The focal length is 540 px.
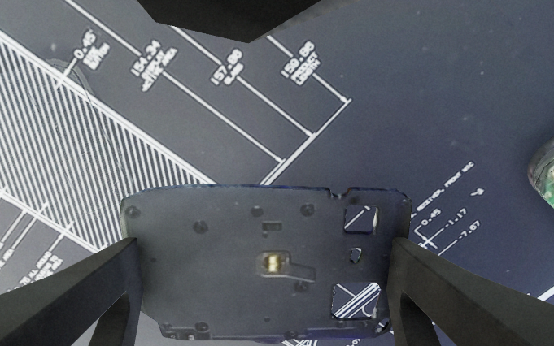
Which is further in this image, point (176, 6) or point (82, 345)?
point (82, 345)

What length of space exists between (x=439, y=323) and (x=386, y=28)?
3.08 inches

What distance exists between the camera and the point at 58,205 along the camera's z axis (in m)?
0.17

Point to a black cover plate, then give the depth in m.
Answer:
(233, 253), 0.129 m

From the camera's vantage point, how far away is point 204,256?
130 millimetres

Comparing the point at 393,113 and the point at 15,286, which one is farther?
the point at 15,286

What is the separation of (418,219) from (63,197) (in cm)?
11.0

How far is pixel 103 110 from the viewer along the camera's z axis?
0.15m

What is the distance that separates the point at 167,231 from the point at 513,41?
0.10m

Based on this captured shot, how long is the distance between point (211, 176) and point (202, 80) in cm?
3.0

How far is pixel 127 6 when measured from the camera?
13.8 cm

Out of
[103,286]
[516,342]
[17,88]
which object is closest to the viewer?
[516,342]

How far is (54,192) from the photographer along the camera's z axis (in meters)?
0.16

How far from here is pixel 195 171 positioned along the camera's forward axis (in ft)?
0.53

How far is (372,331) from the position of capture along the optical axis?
0.14 metres

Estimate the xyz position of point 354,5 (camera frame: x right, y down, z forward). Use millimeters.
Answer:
(20, -43, 138)

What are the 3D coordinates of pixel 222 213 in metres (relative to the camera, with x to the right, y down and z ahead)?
(-0.013, 0.009, 0.124)

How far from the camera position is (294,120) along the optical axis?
0.15 metres
